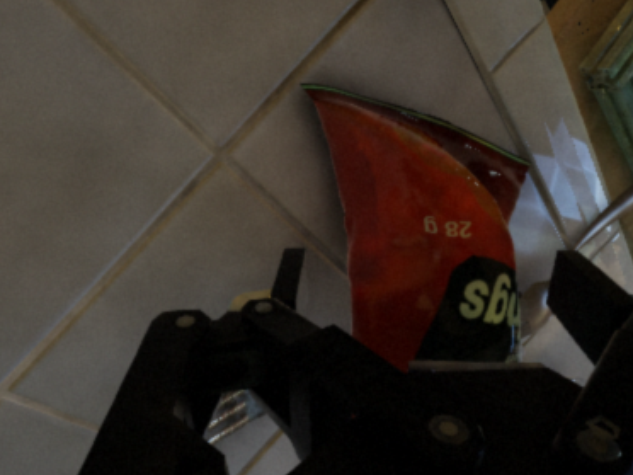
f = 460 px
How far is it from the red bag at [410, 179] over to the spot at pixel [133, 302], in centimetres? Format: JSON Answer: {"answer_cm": 10.8}
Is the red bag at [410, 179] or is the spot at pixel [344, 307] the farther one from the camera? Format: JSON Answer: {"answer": "spot at pixel [344, 307]"}
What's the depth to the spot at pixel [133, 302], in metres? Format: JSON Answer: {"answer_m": 0.169}
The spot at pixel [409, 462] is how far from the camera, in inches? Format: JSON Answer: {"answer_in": 2.8}
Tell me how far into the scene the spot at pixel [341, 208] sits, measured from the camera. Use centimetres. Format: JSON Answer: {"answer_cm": 19.3}
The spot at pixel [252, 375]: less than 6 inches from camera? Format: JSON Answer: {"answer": true}
